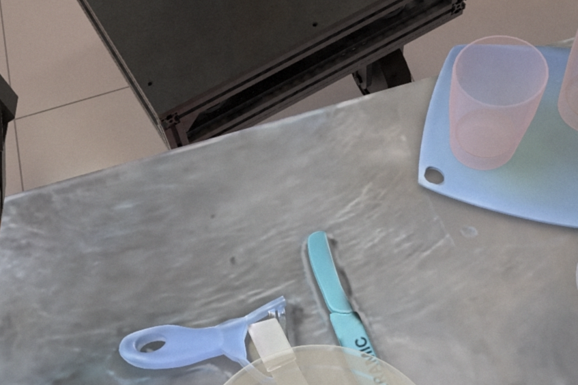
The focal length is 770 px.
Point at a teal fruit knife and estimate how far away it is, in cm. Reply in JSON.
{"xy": [324, 268], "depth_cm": 56.8}
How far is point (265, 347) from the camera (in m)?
0.42
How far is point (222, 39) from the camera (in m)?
1.15
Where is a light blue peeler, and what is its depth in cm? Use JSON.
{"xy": [231, 337], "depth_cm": 54.9}
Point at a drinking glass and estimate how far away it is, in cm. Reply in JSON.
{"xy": [497, 89], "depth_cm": 58.0}
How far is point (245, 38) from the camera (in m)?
1.14
